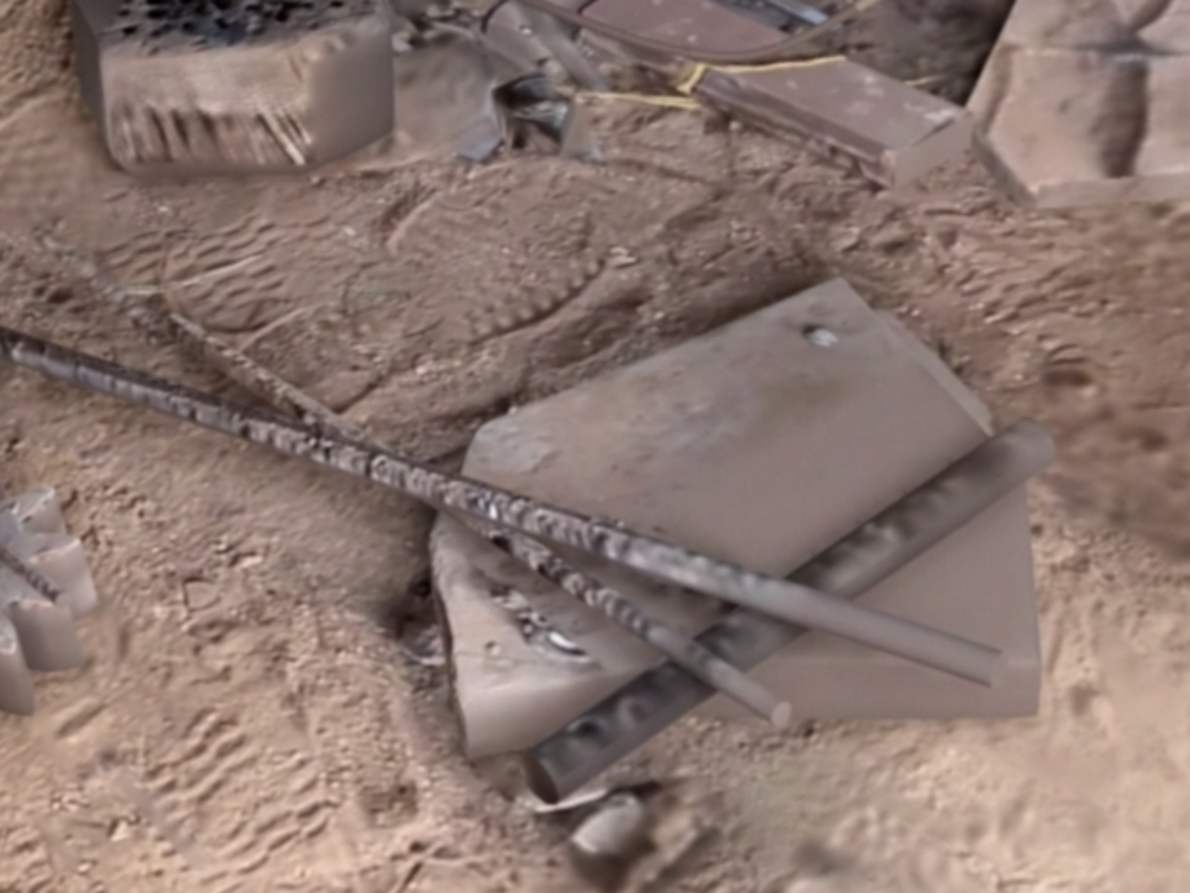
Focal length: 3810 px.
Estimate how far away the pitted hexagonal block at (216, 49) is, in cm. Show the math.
Physical size ≈ 22.0 cm
Endpoints: (76, 55), (392, 43)
Size in pixels = √((392 - 76)² + (55 - 43)²) = 316 px
Distance = focal length × physical size / size in pixels = 3810 × 22.0 / 316 = 265.3 cm
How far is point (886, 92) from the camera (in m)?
2.638
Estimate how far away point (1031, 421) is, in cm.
239.5
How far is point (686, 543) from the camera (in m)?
2.356
